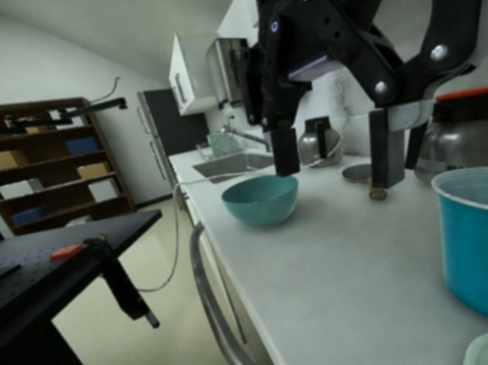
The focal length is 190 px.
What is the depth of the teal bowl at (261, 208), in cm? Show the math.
Physical size ≈ 14.5 cm
Edge pixels: (226, 208), (297, 194)
Apparent size = √((297 − 226)² + (208 − 194)²) = 72 px
Depth = focal length × physical size / apparent size = 190 × 14.5 / 72 = 38.3 cm
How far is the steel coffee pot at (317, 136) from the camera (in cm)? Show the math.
Physical size ≈ 17.4 cm
Edge pixels: (314, 118), (323, 166)
Apparent size = √((323 − 314)² + (166 − 118)²) = 49 px
Depth = focal length × physical size / apparent size = 190 × 17.4 / 49 = 67.5 cm
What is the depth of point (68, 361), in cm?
34.4
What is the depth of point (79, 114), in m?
0.793
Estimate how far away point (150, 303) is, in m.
1.370
